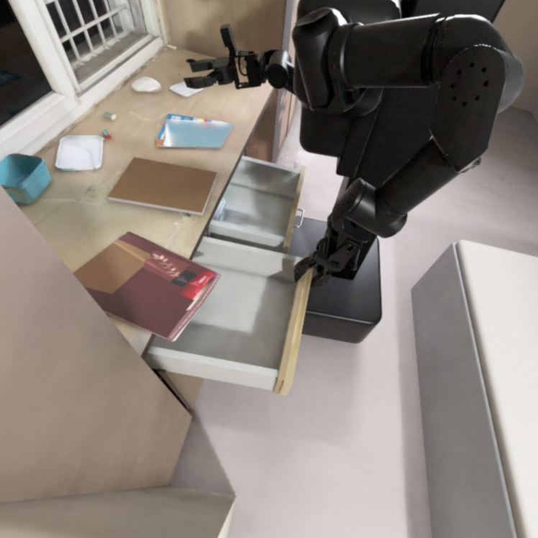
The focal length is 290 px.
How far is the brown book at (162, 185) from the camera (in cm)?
87.3
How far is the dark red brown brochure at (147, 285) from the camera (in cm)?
76.6
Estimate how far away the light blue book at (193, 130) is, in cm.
105.9
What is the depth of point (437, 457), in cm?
119.8
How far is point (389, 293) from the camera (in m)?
1.76
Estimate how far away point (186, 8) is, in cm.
135.3
